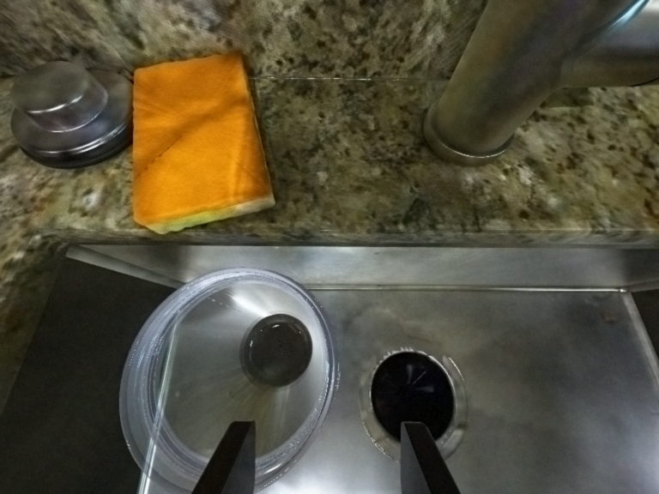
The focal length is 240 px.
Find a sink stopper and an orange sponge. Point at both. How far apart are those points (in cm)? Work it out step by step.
Sink stopper: pixel (56, 117), depth ≈ 13.6 cm
Orange sponge: pixel (195, 140), depth ≈ 13.6 cm
Offset in the image plane ≈ 8.1 cm
Depth offset = 13.6 - 13.6 = 0.0 cm
Distance = √(offset in the image plane² + depth offset²) = √(8.1² + 0.0²) = 8.1 cm
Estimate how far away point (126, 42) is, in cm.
15.7
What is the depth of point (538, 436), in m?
0.238
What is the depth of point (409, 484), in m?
0.061
